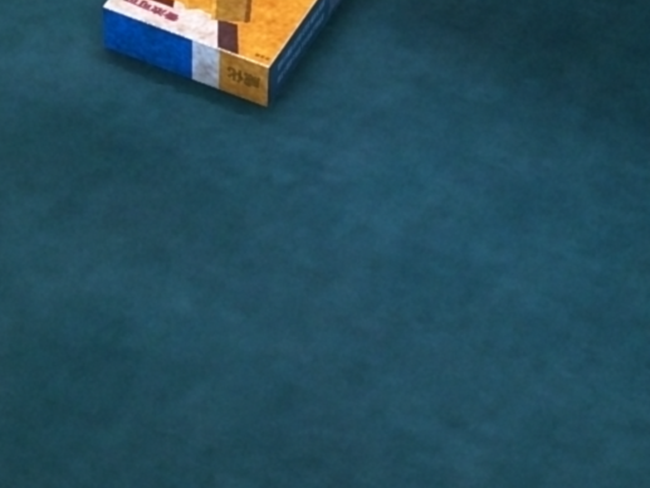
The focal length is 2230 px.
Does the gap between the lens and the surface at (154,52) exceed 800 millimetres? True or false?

True

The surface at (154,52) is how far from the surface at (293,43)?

67 millimetres

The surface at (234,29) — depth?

1047 millimetres

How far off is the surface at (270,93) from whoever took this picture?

1048 millimetres

